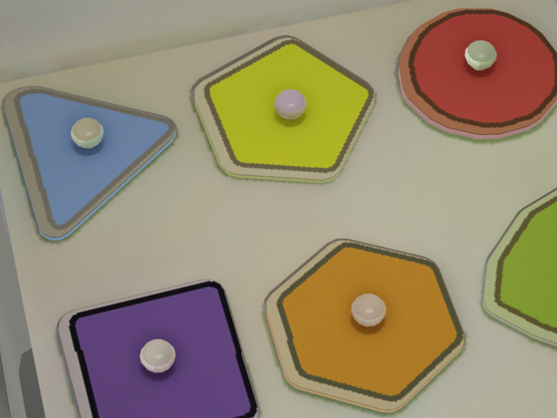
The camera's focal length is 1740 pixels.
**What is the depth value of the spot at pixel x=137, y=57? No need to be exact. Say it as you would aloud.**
Sixty-four centimetres

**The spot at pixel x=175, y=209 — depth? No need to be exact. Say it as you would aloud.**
Sixty centimetres

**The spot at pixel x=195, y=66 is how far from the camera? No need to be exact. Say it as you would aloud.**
Sixty-three centimetres

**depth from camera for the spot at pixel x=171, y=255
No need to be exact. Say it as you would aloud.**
Fifty-nine centimetres

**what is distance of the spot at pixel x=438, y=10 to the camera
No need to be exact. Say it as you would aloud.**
Sixty-five centimetres

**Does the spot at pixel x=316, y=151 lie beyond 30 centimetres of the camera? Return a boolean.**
True

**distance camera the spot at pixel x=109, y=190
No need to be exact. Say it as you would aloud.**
Sixty centimetres

